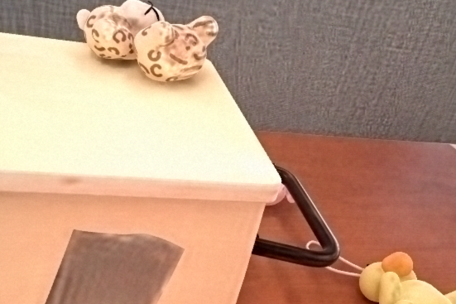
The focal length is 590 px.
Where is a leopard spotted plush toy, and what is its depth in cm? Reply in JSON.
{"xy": [153, 55], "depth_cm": 30.1}
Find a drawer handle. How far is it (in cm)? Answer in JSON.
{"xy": [272, 251], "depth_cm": 30.5}
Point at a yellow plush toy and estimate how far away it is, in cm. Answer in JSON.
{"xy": [391, 276], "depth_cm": 33.6}
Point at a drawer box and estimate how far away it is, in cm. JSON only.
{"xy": [106, 185], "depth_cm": 23.0}
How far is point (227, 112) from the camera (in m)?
0.301
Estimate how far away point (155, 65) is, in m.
0.305
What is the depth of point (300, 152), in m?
0.520
